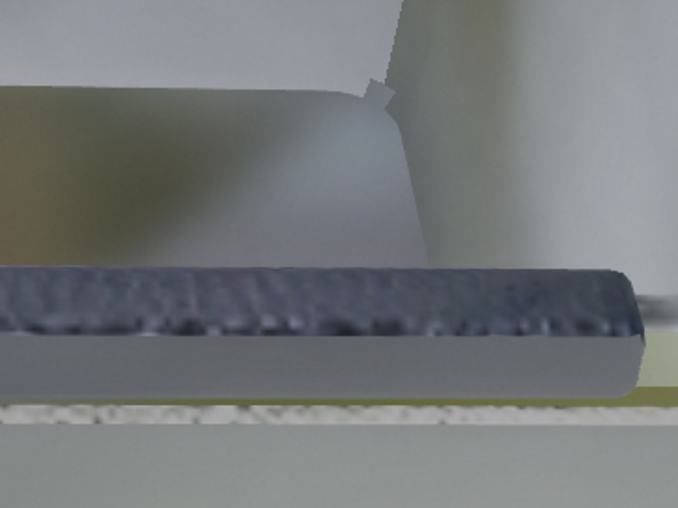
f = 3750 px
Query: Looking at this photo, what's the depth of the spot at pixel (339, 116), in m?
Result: 0.665 m
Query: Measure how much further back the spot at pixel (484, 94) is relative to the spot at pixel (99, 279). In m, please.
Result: 0.188 m
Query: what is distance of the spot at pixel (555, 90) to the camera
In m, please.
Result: 0.573 m
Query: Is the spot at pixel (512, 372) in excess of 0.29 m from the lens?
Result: Yes
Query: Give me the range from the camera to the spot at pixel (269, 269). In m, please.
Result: 0.433 m
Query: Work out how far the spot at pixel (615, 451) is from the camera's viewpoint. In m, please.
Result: 0.418 m
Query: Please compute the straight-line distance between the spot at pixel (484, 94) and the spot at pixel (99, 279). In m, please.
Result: 0.197 m
